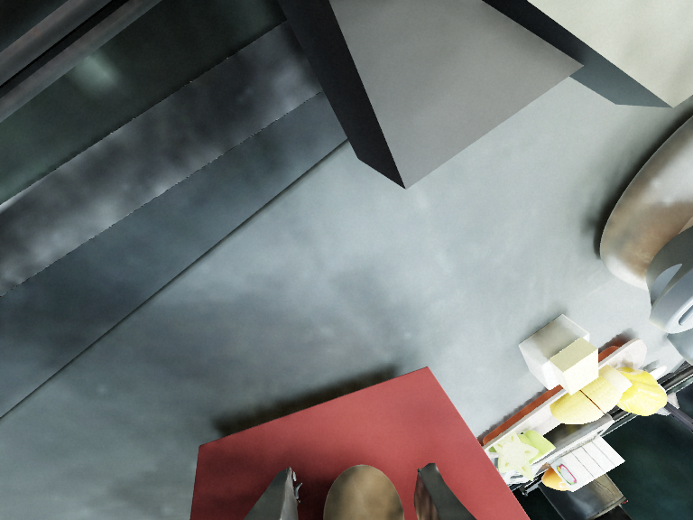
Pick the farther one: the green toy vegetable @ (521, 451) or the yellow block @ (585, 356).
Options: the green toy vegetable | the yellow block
the green toy vegetable
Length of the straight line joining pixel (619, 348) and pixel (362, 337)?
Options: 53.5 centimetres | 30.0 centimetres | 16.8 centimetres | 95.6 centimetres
30.0 centimetres
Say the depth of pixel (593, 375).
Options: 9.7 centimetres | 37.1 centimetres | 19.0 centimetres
19.0 centimetres
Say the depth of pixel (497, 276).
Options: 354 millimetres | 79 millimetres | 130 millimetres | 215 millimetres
130 millimetres
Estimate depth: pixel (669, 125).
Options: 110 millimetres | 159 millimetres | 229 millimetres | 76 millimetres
110 millimetres
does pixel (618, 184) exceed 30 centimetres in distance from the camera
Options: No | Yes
No
